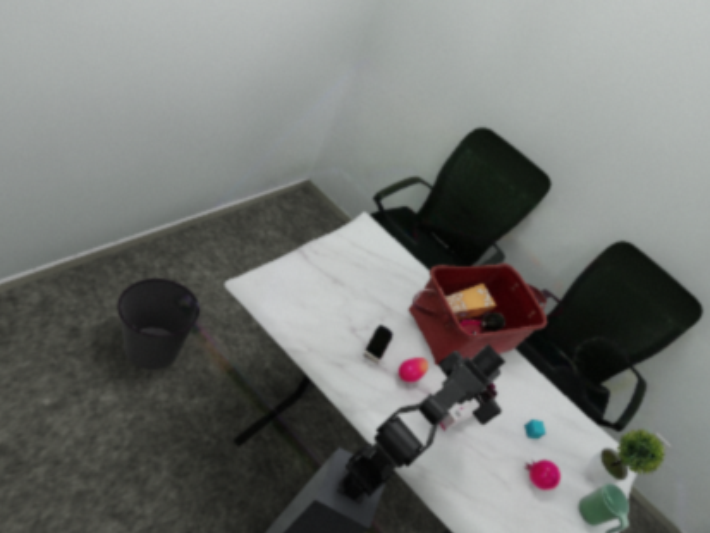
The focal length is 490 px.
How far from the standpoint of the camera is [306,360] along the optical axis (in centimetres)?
131.3

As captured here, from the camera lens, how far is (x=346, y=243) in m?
1.678

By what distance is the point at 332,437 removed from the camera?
6.463ft

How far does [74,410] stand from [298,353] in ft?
2.997

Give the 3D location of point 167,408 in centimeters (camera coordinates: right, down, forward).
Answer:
(-66.7, 52.4, 182.6)

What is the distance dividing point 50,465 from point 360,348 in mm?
1045

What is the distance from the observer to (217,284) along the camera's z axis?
2.281 m

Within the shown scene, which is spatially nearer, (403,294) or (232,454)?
(403,294)

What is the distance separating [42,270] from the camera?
6.496 feet

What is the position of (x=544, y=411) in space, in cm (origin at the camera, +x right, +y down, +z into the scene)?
(61.0, 46.9, 149.3)

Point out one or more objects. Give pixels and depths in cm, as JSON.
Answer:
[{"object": "potted plant", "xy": [643, 451], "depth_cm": 123.2}, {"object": "green mug", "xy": [602, 508], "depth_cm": 121.3}]

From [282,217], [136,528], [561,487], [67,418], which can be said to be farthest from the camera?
[282,217]

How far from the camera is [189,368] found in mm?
1960

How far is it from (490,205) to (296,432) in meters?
1.252

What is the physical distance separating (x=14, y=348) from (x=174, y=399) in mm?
543

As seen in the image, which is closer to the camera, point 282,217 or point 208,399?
point 208,399

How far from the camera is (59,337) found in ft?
6.129

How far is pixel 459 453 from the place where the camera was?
50.36 inches
